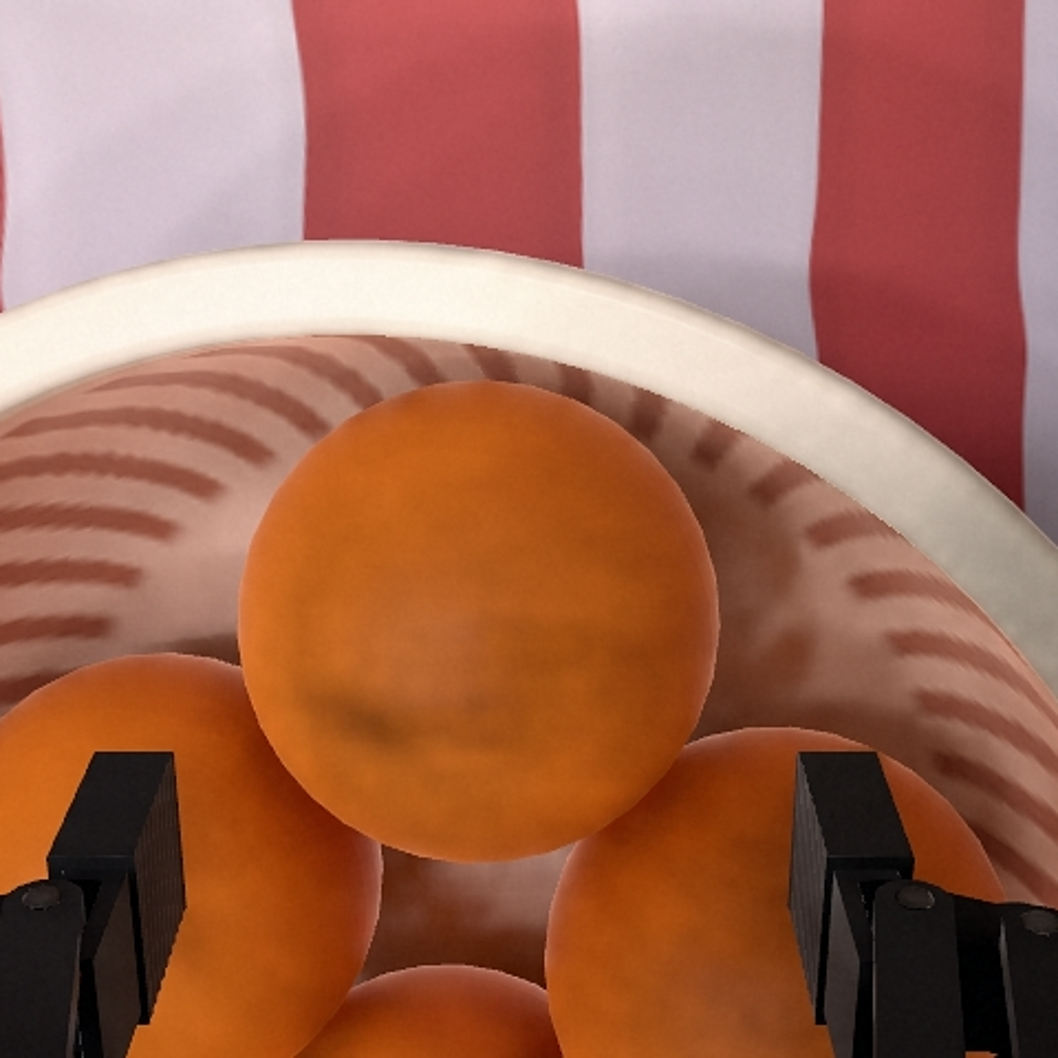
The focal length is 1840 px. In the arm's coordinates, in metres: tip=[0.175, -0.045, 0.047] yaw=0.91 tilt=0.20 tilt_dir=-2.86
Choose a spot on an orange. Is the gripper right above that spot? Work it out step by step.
Orange: at (439, 693)
Spot straight below the gripper: (530, 738)
Error right in the image ~ -0.010 m
Error up in the image ~ 0.006 m
Image right, in the arm's axes = (cos(yaw), sin(yaw)) = (cos(0.91), sin(0.91)) = (0.614, 0.790)
Image up, in the arm's axes = (-sin(yaw), cos(yaw)) = (-0.790, 0.614)
Move = error right * image right + error up * image up = -0.010 * (0.614, 0.790) + 0.006 * (-0.790, 0.614) = (-0.011, -0.004) m
New position = tip + move = (0.175, -0.045) + (-0.011, -0.004) = (0.164, -0.049) m
Distance to move = sqrt((-0.011)**2 + (-0.004)**2) = 0.012 m
Lined up (within 0.02 m)? 0.012 < 0.02, so yes
